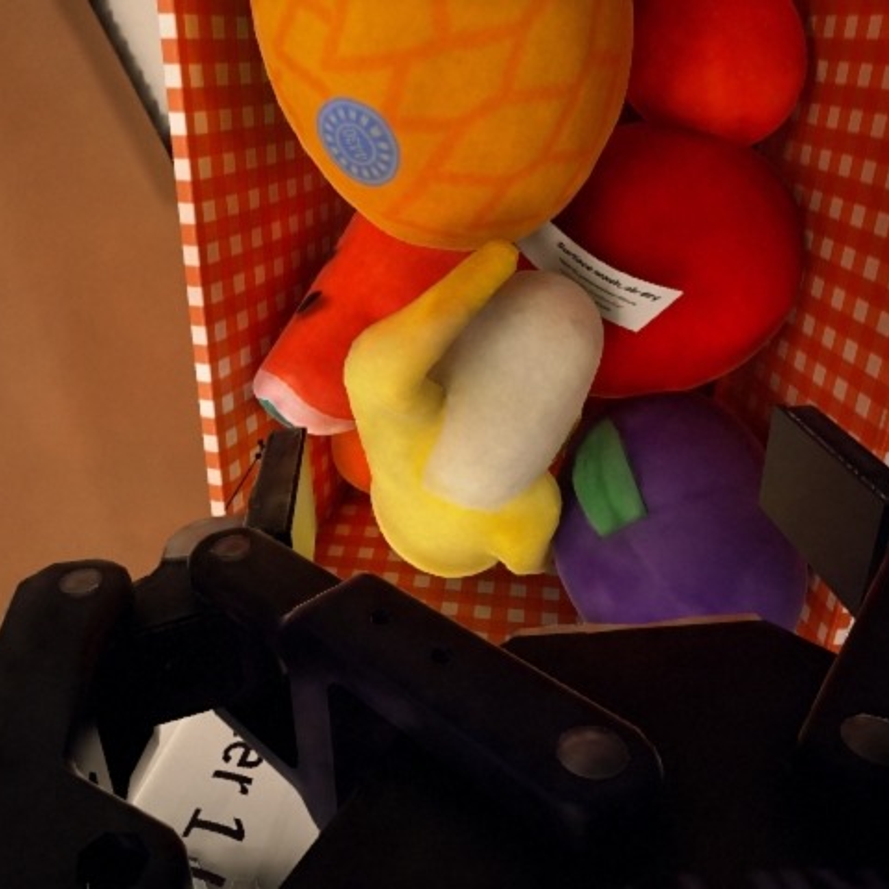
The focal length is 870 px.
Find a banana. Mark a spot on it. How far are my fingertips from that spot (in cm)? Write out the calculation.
Where the fingertips would meet: pixel (528, 432), depth ≈ 17.3 cm
Banana: pixel (478, 441), depth ≈ 21.1 cm
Ahead = object depth - fingertip depth = 21.1 - 17.3 = 3.8 cm
Right of the fingertips ≈ -0.7 cm
Down from the fingertips ≈ 0.2 cm
Total distance = √(ahead² + right² + down²) = √(3.8² + (-0.7)² + 0.2²) = 3.9 cm
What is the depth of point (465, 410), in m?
0.21
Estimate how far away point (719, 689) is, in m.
0.09
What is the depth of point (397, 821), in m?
0.08
